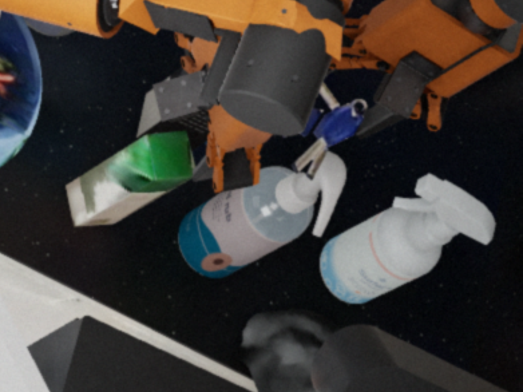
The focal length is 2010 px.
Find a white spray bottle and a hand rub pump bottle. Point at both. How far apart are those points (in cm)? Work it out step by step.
White spray bottle: at (381, 246), depth ≈ 174.3 cm
Hand rub pump bottle: at (229, 237), depth ≈ 169.5 cm
Offset in the image plane ≈ 13.6 cm
Depth offset = 174.3 - 169.5 = 4.8 cm
Straight-line distance = √(offset in the image plane² + depth offset²) = √(13.6² + 4.8²) = 14.4 cm
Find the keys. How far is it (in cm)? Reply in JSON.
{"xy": [336, 130], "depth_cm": 157.5}
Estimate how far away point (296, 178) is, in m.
1.65
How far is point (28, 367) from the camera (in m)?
0.60
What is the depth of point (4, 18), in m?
1.60
